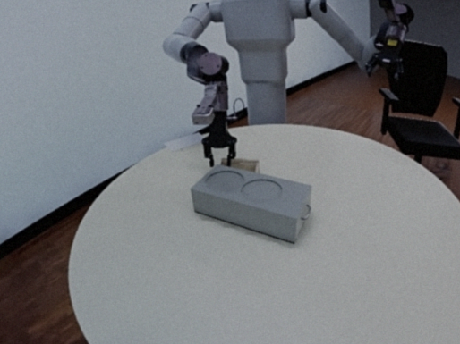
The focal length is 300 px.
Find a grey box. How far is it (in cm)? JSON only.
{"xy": [233, 205], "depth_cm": 61.6}
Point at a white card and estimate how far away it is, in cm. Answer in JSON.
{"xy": [186, 141], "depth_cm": 105.0}
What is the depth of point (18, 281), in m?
1.65
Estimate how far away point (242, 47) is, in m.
1.01
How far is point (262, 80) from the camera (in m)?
1.07
